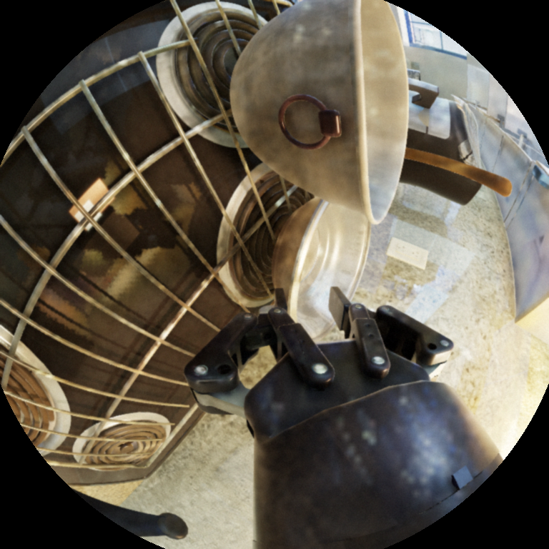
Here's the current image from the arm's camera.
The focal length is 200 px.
Query: How far away from the viewer does the deep metal bowl seen at (314, 86) sit?
Result: 57 millimetres
Query: Which is the more distant of the wire rack seen at (43, 278) and the brown spatula seen at (442, 162)?
Result: the brown spatula
Query: The spot at pixel (243, 314) — depth?
Result: 119 millimetres
Query: Camera-to-spot at pixel (206, 96) range?
Result: 118 millimetres
Query: what depth is the spot at pixel (299, 229) at
Result: 209 millimetres
